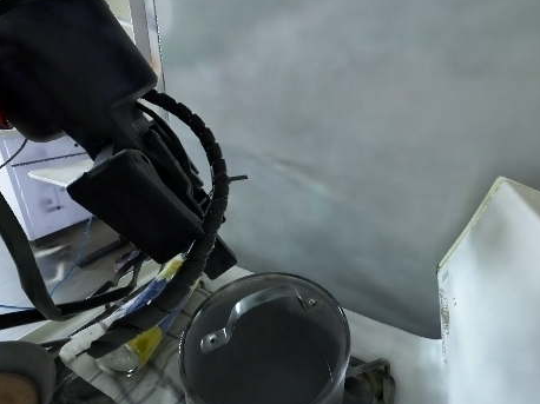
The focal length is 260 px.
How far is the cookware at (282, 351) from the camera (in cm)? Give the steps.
True size ~ 15.7 cm
Edge pixels: (178, 351), (350, 351)
Apparent size = 350 - 178 = 172 px
Depth = focal length * true size / apparent size = 260 * 15.7 / 172 = 23.7 cm
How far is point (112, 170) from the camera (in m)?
0.104
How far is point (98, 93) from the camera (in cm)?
12.1
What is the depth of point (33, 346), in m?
0.310
